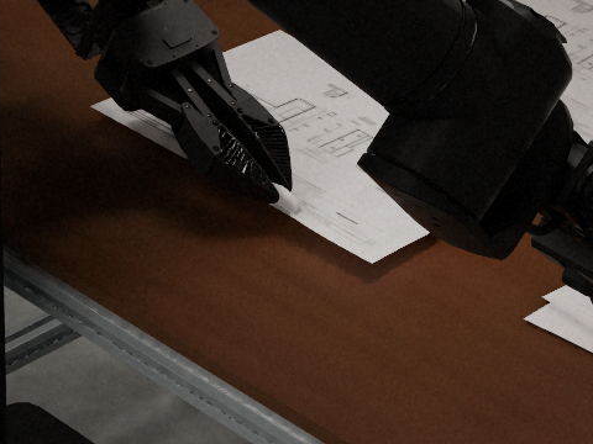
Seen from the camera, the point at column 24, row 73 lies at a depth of 8.1 feet.
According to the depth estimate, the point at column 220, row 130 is 7.5 feet from the camera.
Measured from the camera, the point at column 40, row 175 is 7.7 feet away.
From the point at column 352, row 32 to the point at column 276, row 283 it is 1.9 feet.
